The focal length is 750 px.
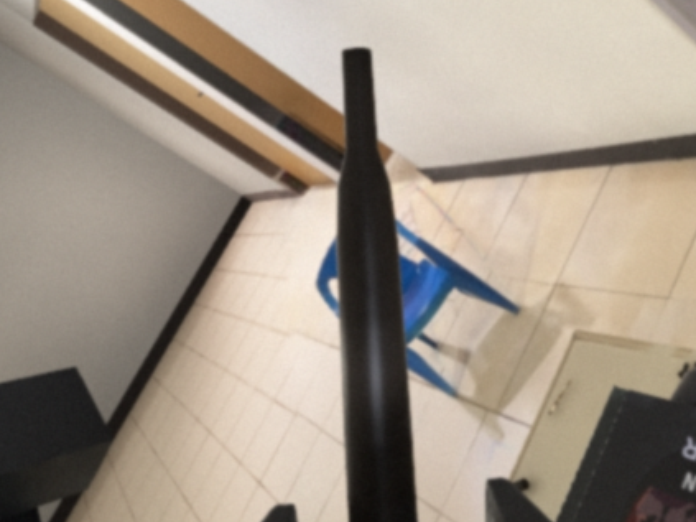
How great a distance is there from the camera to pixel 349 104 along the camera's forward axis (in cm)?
9.7

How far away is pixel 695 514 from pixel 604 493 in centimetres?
4.6

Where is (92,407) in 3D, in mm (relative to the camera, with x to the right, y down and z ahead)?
(-65, 37, 198)

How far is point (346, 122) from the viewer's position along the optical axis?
0.10 m

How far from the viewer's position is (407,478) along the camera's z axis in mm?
99

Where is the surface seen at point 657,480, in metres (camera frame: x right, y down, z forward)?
(0.127, 0.089, 0.310)

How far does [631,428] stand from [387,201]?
0.28 meters

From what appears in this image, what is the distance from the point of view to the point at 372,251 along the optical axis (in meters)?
0.10

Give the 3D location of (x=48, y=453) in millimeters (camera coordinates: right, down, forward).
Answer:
(-70, 45, 183)

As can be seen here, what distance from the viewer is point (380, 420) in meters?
0.10

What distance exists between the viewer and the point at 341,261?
0.10 m

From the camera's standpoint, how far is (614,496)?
1.065 ft

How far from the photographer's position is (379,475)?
0.321 feet

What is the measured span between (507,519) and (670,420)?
26.1 cm

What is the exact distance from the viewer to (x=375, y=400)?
9.7cm

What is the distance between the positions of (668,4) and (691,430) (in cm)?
156.0
